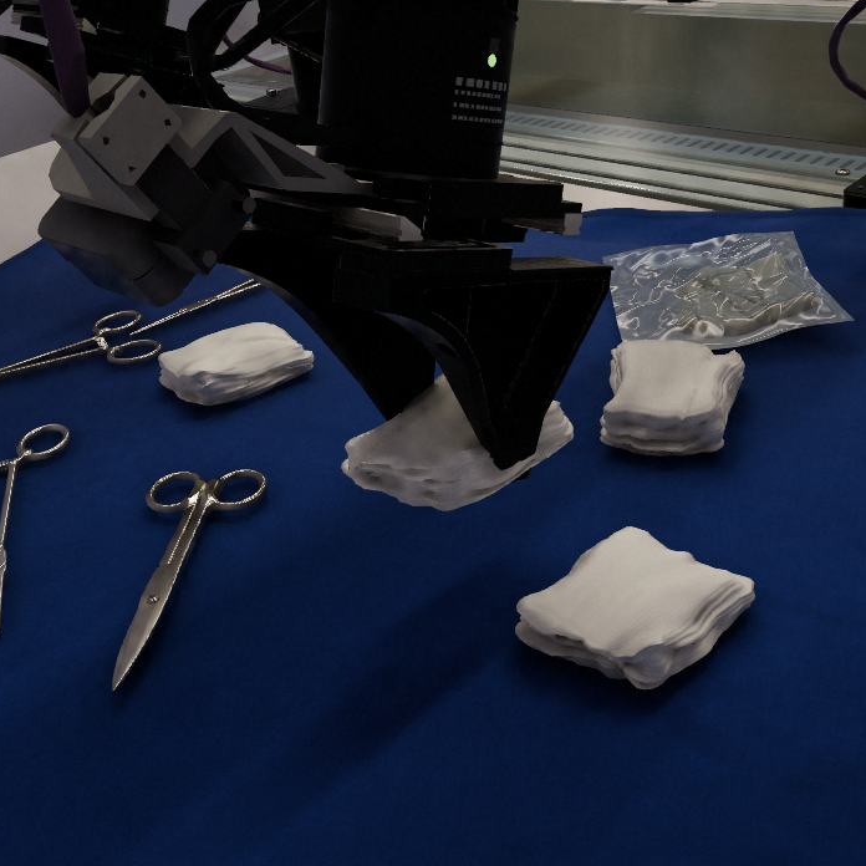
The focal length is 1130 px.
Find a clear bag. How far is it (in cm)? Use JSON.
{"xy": [768, 289], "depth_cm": 58.2}
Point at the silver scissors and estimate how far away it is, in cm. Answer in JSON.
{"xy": [173, 569], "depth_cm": 44.4}
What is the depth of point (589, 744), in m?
0.349
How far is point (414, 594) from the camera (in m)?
0.424
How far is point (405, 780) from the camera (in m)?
0.346
